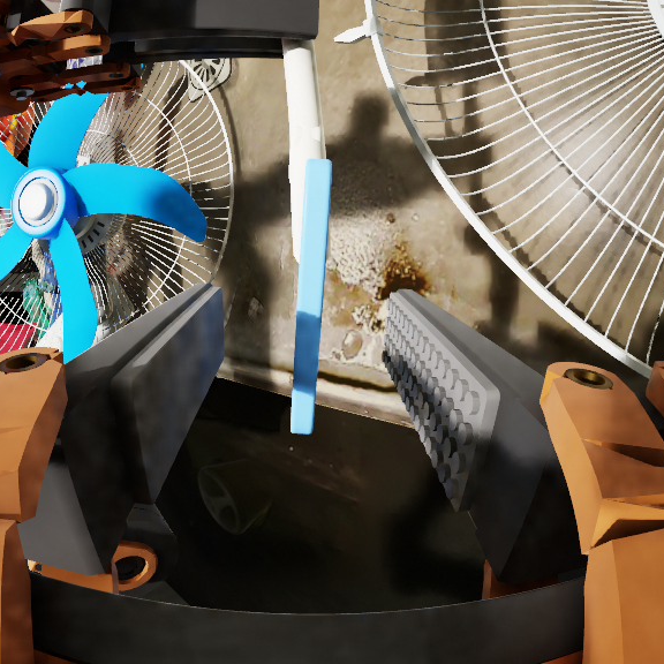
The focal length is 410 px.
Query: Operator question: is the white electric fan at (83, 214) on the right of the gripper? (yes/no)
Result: No
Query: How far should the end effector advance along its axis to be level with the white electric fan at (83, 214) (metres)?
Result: 0.301 metres ahead.
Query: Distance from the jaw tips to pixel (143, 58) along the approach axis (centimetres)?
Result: About 3.8 centimetres along the axis.
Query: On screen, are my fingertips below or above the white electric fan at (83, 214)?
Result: In the picture, the fingertips are below the white electric fan at (83, 214).
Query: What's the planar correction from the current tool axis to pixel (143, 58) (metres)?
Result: Shift 0.059 metres to the left and 0.092 metres up.
